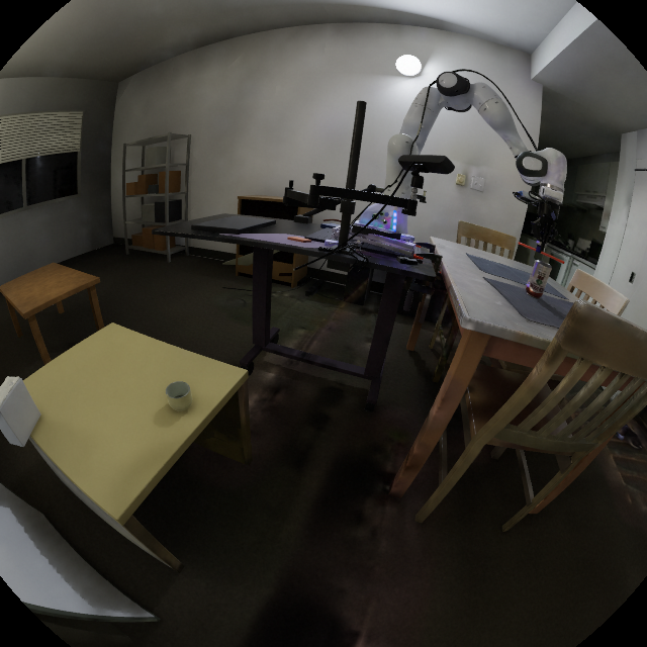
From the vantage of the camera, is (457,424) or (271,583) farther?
(457,424)

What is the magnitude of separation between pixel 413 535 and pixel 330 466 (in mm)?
420

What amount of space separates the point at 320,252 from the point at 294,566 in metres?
1.013

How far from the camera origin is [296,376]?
4.826 feet

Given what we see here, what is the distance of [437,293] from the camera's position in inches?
84.03

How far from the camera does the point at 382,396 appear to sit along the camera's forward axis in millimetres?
1400

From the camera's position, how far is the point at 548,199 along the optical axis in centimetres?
63.0

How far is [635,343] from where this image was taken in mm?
265

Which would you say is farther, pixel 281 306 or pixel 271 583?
pixel 281 306

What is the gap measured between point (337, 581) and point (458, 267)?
1.119 metres

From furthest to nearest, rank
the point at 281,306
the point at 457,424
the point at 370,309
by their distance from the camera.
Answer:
the point at 370,309, the point at 281,306, the point at 457,424

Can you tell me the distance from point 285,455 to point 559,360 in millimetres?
976

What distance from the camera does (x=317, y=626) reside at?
46.0cm

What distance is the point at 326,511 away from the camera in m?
0.828

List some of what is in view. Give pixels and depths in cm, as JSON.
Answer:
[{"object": "dark blue placemat", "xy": [488, 267], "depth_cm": 102.4}, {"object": "dark grey placemat", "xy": [540, 308], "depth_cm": 65.8}, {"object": "chair", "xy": [535, 427], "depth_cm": 64.4}, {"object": "white carton", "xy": [20, 425], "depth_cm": 35.4}]

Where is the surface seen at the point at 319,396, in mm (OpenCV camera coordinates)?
(-17, 359, 1355)

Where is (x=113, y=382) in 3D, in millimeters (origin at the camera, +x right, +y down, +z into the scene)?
(-581, 164, 622)

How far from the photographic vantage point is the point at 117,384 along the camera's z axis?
0.619 meters
